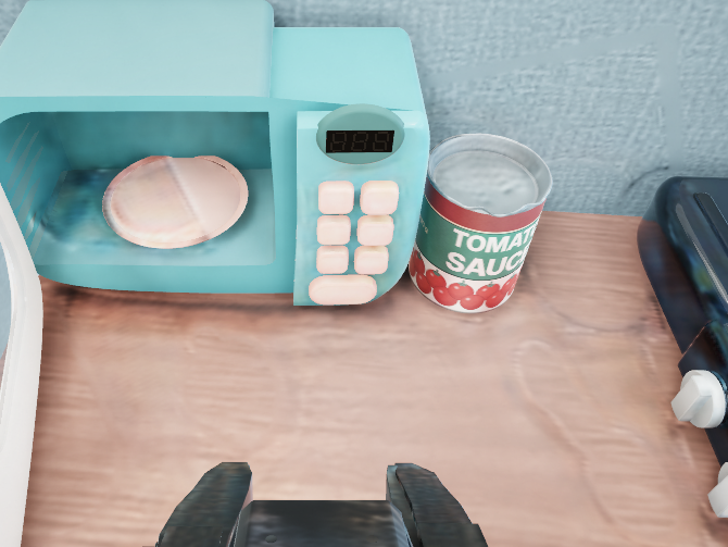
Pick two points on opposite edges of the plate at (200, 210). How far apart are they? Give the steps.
Real span ≈ 8.7 cm
Edge pixels: (102, 202), (246, 202)
Span in pixels = 246 - 102 = 144 px
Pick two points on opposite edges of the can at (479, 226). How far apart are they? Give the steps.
Real span ≈ 10.4 cm
Edge pixels: (462, 313), (497, 136)
Span in pixels = sqrt((497 - 462)^2 + (313 - 136)^2) = 180 px
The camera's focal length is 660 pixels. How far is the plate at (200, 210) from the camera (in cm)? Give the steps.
Distance = focal length * real span / span in pixels = 660 * 8.7 / 144 = 39.9 cm
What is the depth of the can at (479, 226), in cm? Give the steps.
Distance = focal length * real span / span in pixels = 660 * 10.4 / 180 = 38.1 cm
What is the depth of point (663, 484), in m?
0.321
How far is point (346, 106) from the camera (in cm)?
29.2
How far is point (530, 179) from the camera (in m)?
0.365
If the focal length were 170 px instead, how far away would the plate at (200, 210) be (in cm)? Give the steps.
Distance = focal length * real span / span in pixels = 170 * 8.7 / 144 = 10.3 cm
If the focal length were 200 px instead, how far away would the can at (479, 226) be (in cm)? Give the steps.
Distance = focal length * real span / span in pixels = 200 * 10.4 / 180 = 11.6 cm
